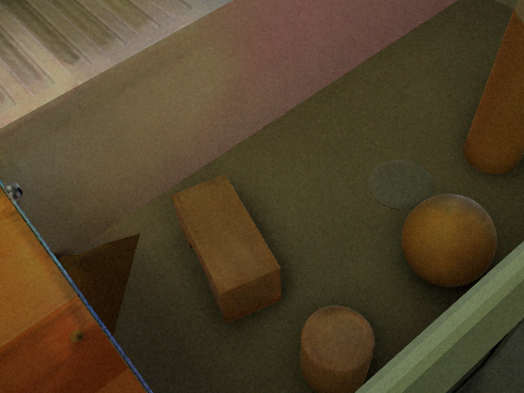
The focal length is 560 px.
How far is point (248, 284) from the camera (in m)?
0.244
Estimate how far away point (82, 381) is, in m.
0.159
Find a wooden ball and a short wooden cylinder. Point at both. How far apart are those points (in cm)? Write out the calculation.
Wooden ball: at (437, 249), depth ≈ 23.9 cm
Short wooden cylinder: at (338, 338), depth ≈ 22.4 cm
Gap in the image plane ≈ 5.7 cm
Depth gap = 23.9 - 22.4 = 1.5 cm
Distance = √(gap in the image plane² + depth gap²) = √(5.7² + 1.5²) = 5.9 cm
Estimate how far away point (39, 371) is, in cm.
16.1
